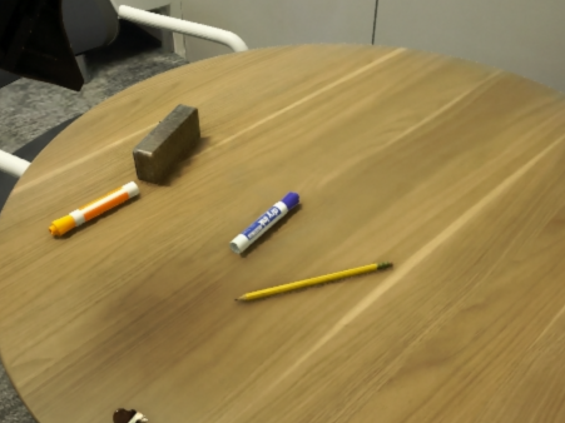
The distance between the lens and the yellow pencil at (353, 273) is 71.0 cm.
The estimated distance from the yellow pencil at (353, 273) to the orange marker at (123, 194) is 31.1 cm.
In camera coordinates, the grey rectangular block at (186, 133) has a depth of 88.3 cm.
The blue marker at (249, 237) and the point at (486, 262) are 27.8 cm apart.
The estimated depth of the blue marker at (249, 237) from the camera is 74.2 cm.
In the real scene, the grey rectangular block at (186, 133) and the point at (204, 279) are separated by 25.8 cm, point to point.
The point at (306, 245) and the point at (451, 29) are 99.2 cm apart.
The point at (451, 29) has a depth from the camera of 153.0 cm.
